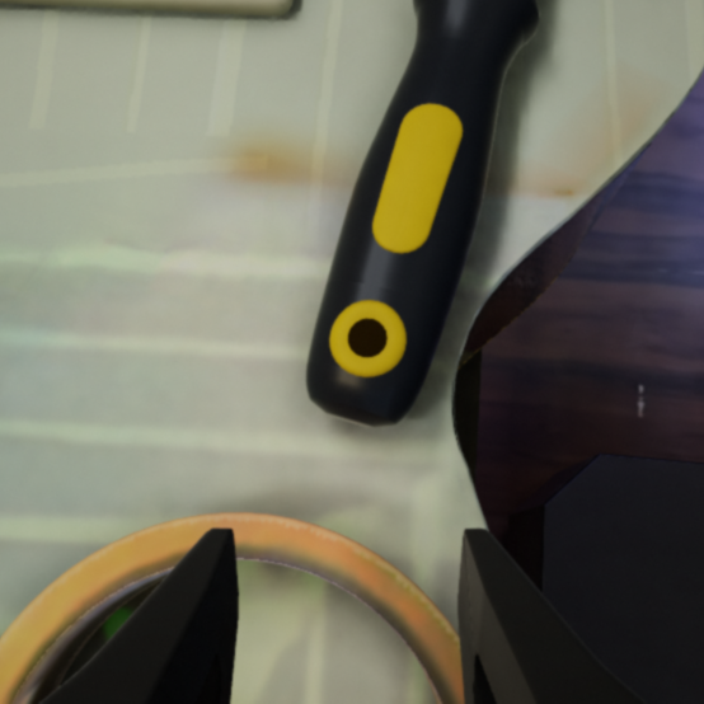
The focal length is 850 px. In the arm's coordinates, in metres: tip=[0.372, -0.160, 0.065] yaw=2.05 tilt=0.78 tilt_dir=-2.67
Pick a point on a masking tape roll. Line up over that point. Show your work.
Masking tape roll: at (32, 641)
Spot straight below the gripper: (349, 565)
Offset right in the picture ≈ -0.053 m
Offset up in the picture ≈ -0.012 m
Picture right, in the arm's axes = (cos(yaw), sin(yaw)) = (cos(2.05), sin(2.05)) = (-0.461, 0.887)
Picture up, in the arm's axes = (-sin(yaw), cos(yaw)) = (-0.887, -0.461)
Move = offset right × picture right + offset up × picture up = -0.053 × (-0.461, 0.887) + (-0.012) × (-0.887, -0.461) = (0.035, -0.041) m
Goal = tip + move = (0.372, -0.160) + (0.035, -0.041) = (0.407, -0.201) m
Length of the move = √(0.035² + (-0.041)²) = 0.054 m
Lined up already (within 0.02 m)? 0.054 ≥ 0.02, so no
